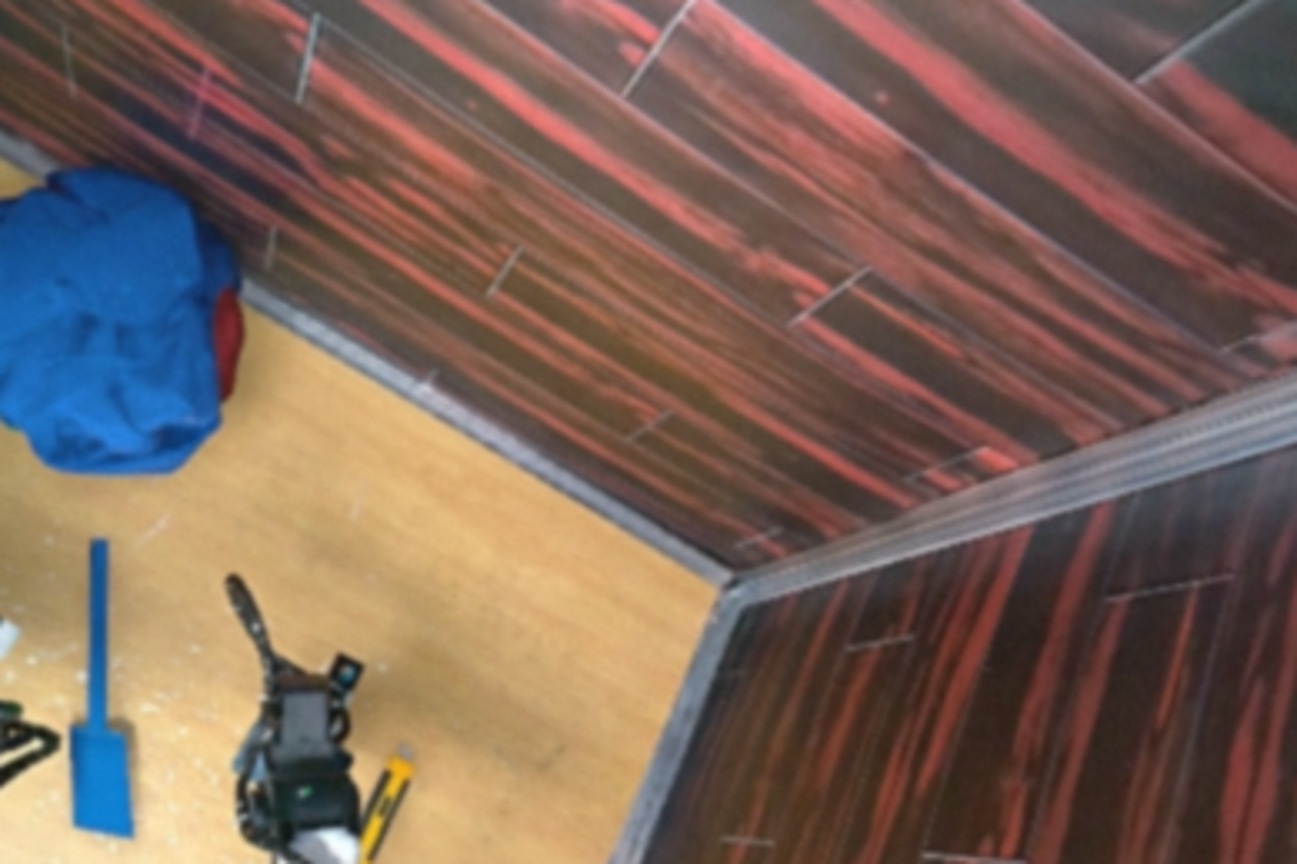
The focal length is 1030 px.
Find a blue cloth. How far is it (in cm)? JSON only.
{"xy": [135, 305], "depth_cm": 105.9}
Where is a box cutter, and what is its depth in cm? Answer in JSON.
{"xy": [368, 835], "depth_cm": 115.3}
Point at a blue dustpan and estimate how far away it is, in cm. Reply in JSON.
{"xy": [88, 772], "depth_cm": 107.5}
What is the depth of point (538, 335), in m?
1.073
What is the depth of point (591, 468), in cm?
132.8
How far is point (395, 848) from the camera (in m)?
1.176
